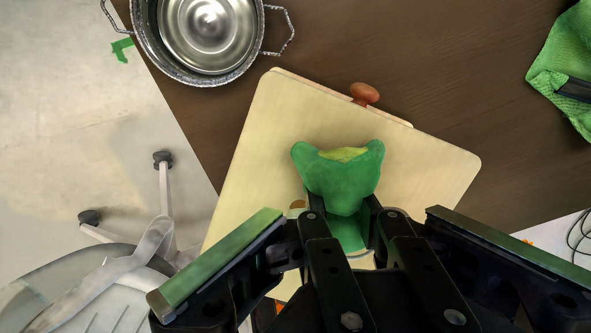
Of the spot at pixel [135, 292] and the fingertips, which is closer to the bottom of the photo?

The spot at pixel [135, 292].

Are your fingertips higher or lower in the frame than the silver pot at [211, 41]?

Lower.

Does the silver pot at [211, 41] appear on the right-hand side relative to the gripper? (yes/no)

No.

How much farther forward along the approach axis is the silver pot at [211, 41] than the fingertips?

121 mm.

